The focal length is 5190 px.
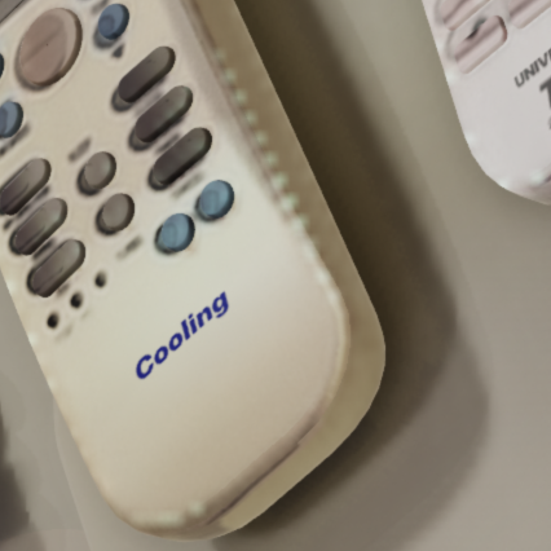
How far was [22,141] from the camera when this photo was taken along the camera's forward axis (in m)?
0.93

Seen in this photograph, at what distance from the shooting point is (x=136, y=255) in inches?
35.38

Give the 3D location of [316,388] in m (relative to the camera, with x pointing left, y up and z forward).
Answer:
(-0.007, -0.019, 0.872)

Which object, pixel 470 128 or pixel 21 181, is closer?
pixel 470 128

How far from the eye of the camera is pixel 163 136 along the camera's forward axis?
2.958 feet

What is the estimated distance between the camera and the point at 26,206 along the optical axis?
36.22 inches

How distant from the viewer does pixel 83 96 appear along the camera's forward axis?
91.7 cm

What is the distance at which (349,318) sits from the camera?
0.87 m

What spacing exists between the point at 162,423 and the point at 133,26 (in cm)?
7.4

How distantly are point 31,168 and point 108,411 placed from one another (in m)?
0.05

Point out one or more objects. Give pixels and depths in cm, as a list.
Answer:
- cream ac remote (139, 153): 90.4 cm

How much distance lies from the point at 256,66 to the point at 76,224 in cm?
4.2

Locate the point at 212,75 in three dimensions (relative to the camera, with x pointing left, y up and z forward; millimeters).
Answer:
(11, 35, 899)

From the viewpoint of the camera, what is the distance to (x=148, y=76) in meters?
0.91

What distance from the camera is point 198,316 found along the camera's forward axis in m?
0.89

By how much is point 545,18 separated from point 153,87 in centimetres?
8.1
